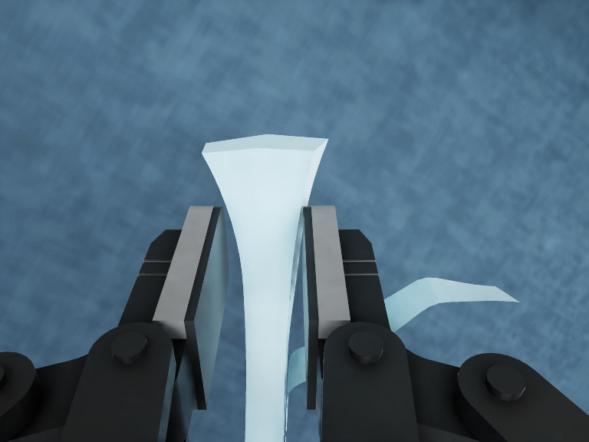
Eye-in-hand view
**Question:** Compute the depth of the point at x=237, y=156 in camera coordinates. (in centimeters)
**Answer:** 11.0 centimeters

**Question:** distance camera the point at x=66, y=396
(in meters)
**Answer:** 0.077 meters

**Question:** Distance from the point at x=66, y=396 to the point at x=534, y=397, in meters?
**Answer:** 0.065 meters

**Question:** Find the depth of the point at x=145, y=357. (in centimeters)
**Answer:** 7.7 centimeters

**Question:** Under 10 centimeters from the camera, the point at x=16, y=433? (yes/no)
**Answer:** Yes

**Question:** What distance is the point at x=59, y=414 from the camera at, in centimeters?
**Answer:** 7.5 centimeters

